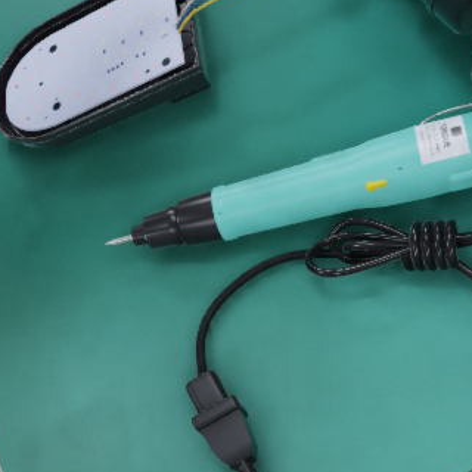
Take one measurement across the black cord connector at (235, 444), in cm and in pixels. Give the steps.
Real span ≈ 2.4 cm
Endpoints: (216, 456), (253, 435)
Span in pixels = √((253 − 216)² + (456 − 435)²) = 43 px
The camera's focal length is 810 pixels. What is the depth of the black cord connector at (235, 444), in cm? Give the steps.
Distance = focal length × real span / span in pixels = 810 × 2.4 / 43 = 45.2 cm
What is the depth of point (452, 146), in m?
0.454
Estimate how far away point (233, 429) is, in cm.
46.2
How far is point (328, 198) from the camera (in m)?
0.486
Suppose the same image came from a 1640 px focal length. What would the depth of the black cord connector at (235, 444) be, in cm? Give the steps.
Distance = focal length × real span / span in pixels = 1640 × 2.4 / 43 = 91.5 cm
